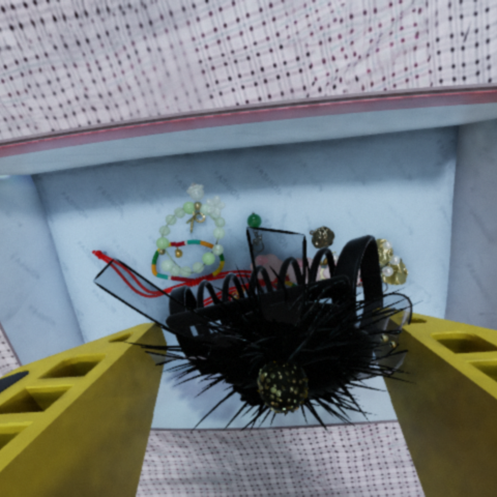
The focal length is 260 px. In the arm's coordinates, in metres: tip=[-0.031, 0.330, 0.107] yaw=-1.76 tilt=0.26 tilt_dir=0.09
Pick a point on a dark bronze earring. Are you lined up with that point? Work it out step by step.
Dark bronze earring: at (319, 238)
Going straight down, the gripper lands at: (271, 257)
Error right in the picture ~ 0.031 m
Error up in the picture ~ 0.011 m
Picture right, in the arm's axes = (cos(yaw), sin(yaw)) = (cos(-1.76), sin(-1.76)) = (-0.188, -0.982)
Picture up, in the arm's axes = (-sin(yaw), cos(yaw)) = (0.982, -0.188)
Move = error right * picture right + error up * picture up = 0.031 * (-0.188, -0.982) + 0.011 * (0.982, -0.188) = (0.005, -0.033) m
Target = tip + move = (-0.031, 0.330) + (0.005, -0.033) = (-0.026, 0.297) m
Length of the move = sqrt(0.005**2 + (-0.033)**2) = 0.033 m
Lined up (within 0.02 m)? 0.033 >= 0.02, so no
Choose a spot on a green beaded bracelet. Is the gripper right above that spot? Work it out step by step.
Green beaded bracelet: at (210, 207)
Going straight down, the gripper lands at: (271, 257)
Error right in the picture ~ -0.037 m
Error up in the picture ~ 0.036 m
Picture right, in the arm's axes = (cos(yaw), sin(yaw)) = (cos(-1.76), sin(-1.76)) = (-0.188, -0.982)
Picture up, in the arm's axes = (-sin(yaw), cos(yaw)) = (0.982, -0.188)
Move = error right * picture right + error up * picture up = -0.037 * (-0.188, -0.982) + 0.036 * (0.982, -0.188) = (0.042, 0.030) m
Target = tip + move = (-0.031, 0.330) + (0.042, 0.030) = (0.011, 0.360) m
Length of the move = sqrt(0.042**2 + 0.030**2) = 0.052 m
Lined up (within 0.02 m)? 0.052 >= 0.02, so no
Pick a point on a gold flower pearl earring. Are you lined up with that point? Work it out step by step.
Gold flower pearl earring: at (400, 278)
Going straight down, the gripper lands at: (271, 257)
Error right in the picture ~ 0.081 m
Error up in the picture ~ -0.016 m
Picture right, in the arm's axes = (cos(yaw), sin(yaw)) = (cos(-1.76), sin(-1.76)) = (-0.188, -0.982)
Picture up, in the arm's axes = (-sin(yaw), cos(yaw)) = (0.982, -0.188)
Move = error right * picture right + error up * picture up = 0.081 * (-0.188, -0.982) + (-0.016) * (0.982, -0.188) = (-0.031, -0.077) m
Target = tip + move = (-0.031, 0.330) + (-0.031, -0.077) = (-0.062, 0.253) m
Length of the move = sqrt((-0.031)**2 + (-0.077)**2) = 0.083 m
Lined up (within 0.02 m)? 0.083 >= 0.02, so no
